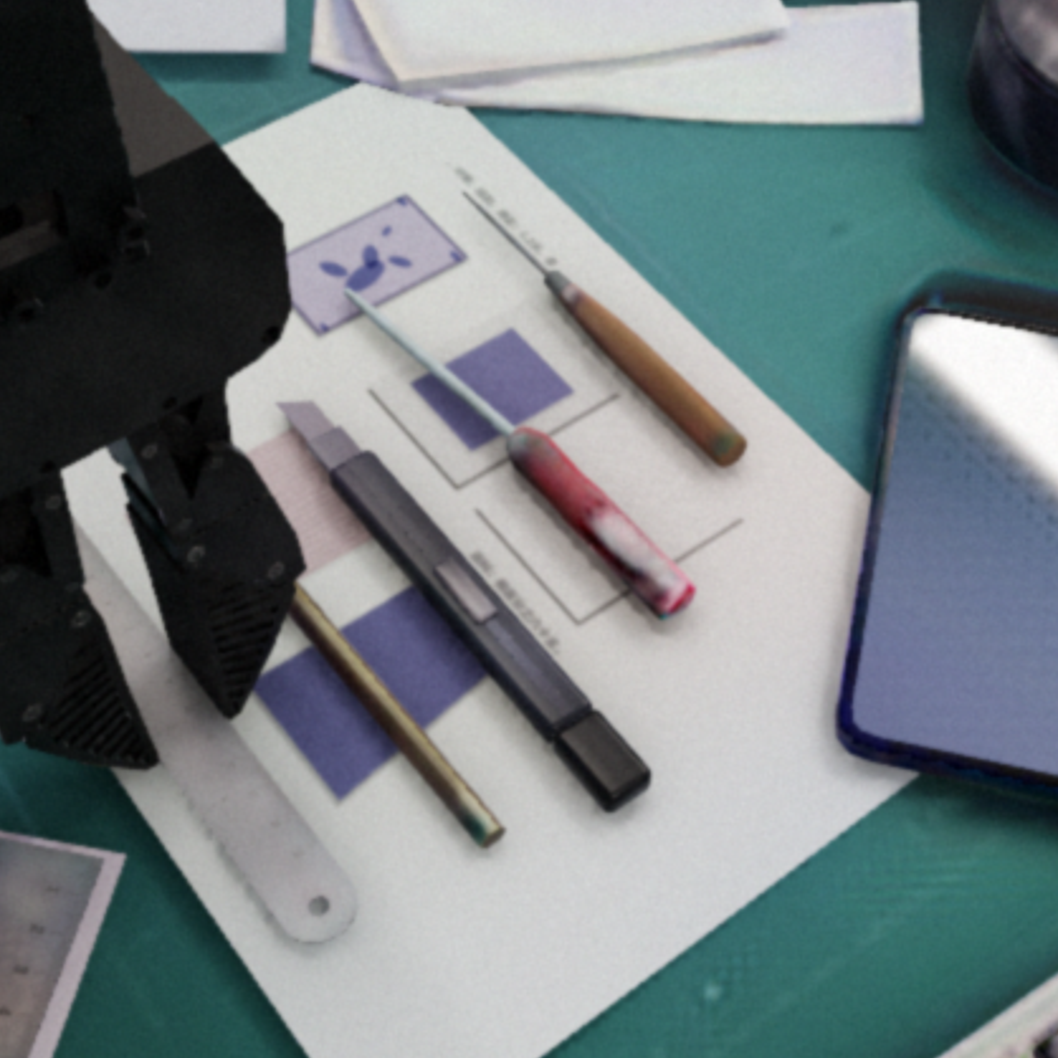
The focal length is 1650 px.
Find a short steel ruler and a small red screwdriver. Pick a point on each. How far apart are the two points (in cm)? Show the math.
Short steel ruler: pixel (226, 806), depth ≈ 40.0 cm
Small red screwdriver: pixel (565, 479), depth ≈ 44.9 cm
Gap in the image plane ≈ 11.6 cm
Depth gap = 44.9 - 40.0 = 4.9 cm
Distance = √(gap in the image plane² + depth gap²) = √(11.6² + 4.9²) = 12.6 cm
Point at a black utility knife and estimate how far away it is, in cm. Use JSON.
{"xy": [426, 560], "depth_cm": 43.8}
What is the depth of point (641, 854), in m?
0.404
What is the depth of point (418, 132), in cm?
54.0
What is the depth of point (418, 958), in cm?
38.5
